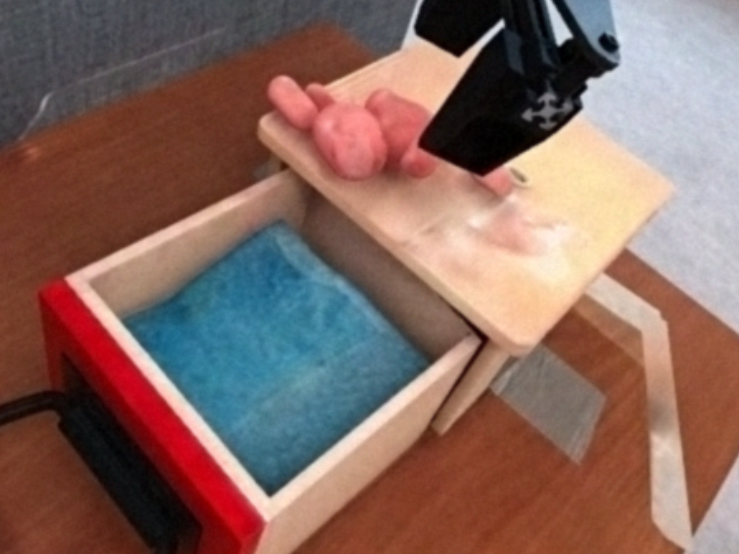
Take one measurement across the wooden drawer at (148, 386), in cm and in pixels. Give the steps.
Actual size ≈ 13.6 cm
Endpoints: (56, 283), (295, 549)
Apparent size = sqrt((295 - 56)^2 + (549 - 283)^2) = 358 px
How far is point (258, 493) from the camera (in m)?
0.239
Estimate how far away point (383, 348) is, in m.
0.318
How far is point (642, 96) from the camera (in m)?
1.962
